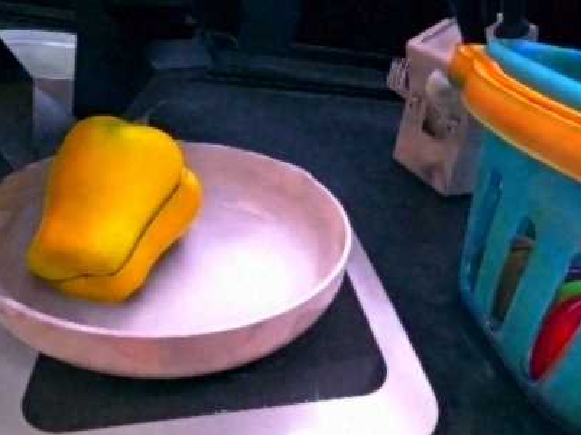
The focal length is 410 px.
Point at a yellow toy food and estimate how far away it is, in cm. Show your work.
Position in the image: (99, 187)
Edges: (86, 274), (129, 123)
Apparent size = sqrt((129 - 86)**2 + (274 - 123)**2) = 157 px
Physical size ~ 5.2 cm
Distance from the camera = focal length * physical size / apparent size = 410 * 5.2 / 157 = 13.6 cm
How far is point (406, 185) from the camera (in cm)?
36.0
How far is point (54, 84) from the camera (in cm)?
25.1
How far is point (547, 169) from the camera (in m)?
0.150
